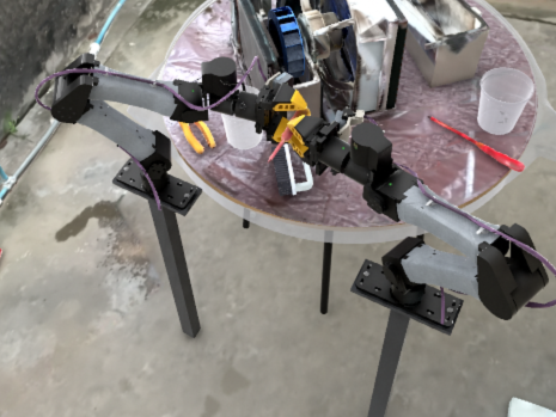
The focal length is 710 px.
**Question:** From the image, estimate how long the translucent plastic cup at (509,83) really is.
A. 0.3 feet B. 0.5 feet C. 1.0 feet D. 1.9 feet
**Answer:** B.

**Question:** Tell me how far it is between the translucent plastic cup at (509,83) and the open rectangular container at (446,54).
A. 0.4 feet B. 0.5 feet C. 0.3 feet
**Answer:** B.

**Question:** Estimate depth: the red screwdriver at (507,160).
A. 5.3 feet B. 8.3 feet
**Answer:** A.

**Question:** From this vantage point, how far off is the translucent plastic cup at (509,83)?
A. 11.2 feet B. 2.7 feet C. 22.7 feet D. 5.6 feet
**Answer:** D.

